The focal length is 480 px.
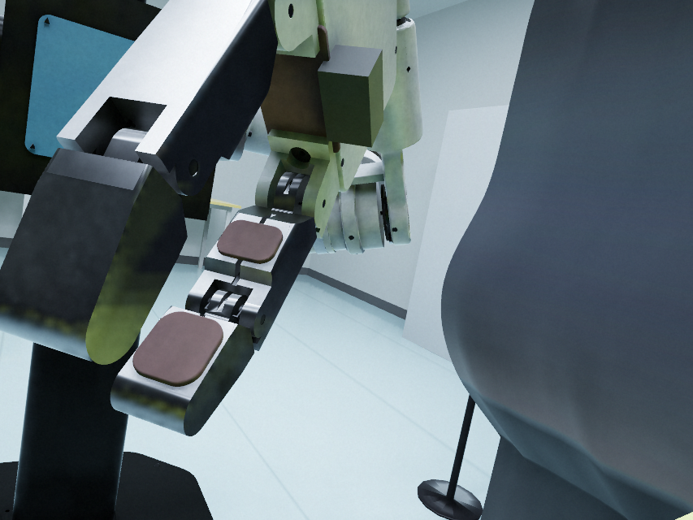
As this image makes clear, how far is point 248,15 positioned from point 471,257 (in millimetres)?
1082

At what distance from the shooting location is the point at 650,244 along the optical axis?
844mm

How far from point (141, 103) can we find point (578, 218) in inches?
39.91

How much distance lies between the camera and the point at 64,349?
0.123 m

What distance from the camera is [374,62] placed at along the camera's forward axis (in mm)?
216

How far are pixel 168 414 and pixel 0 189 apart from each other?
23.09 inches

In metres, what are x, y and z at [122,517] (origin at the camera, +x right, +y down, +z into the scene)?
(-0.416, 0.476, 0.877)

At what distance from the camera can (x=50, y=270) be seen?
124mm

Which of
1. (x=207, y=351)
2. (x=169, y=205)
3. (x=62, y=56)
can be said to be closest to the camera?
(x=169, y=205)

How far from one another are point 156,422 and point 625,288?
34.10 inches

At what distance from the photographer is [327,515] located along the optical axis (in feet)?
4.648

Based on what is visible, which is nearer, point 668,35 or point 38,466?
point 38,466

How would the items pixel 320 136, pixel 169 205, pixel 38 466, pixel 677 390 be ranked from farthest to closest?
pixel 677 390, pixel 38 466, pixel 320 136, pixel 169 205

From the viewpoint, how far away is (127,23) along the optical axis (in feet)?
2.094

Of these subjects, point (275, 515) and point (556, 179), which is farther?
point (275, 515)

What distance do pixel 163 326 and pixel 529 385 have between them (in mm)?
993

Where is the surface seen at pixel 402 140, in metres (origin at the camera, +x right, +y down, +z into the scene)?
(0.059, -0.127, 0.514)

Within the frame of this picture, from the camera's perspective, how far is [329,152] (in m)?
0.258

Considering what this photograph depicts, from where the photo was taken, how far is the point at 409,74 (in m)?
0.481

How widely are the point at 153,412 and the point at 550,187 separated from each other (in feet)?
3.433

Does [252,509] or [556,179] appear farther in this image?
[252,509]

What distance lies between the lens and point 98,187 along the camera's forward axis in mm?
127

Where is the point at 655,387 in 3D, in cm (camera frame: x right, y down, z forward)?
(50.3, 20.7, 79.7)
